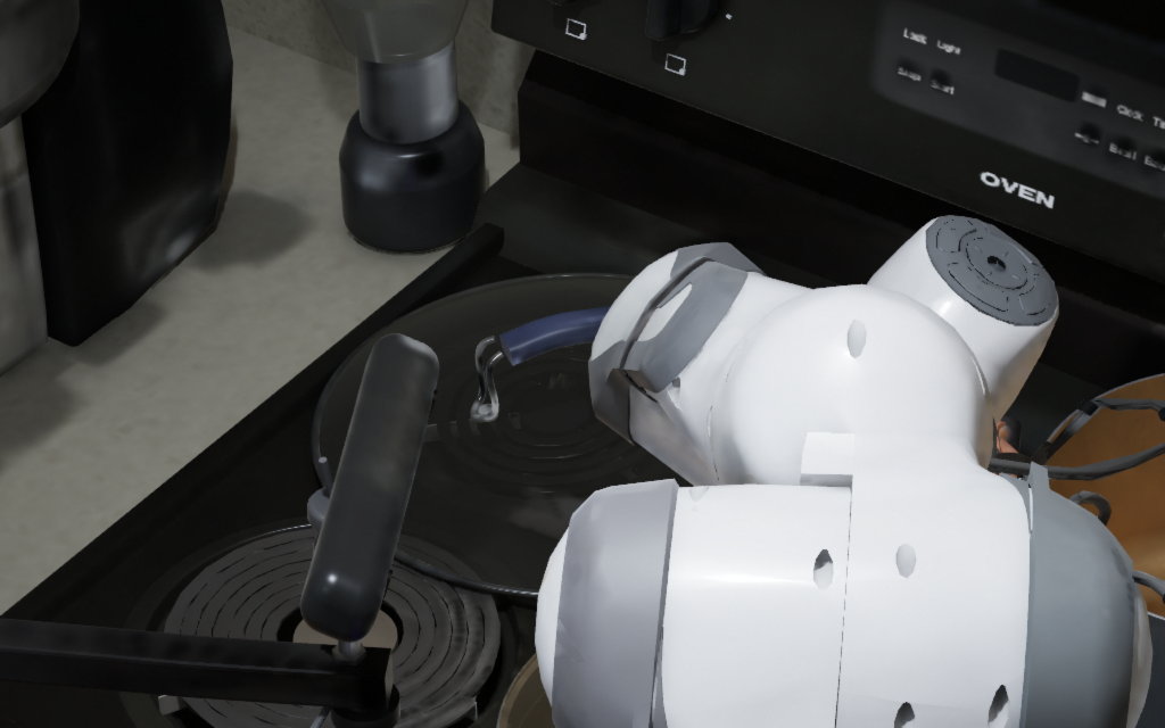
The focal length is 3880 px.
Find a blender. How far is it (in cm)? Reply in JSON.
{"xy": [414, 188], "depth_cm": 252.4}
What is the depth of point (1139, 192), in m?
2.183
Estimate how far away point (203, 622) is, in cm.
219.3
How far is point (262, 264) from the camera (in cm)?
255.7
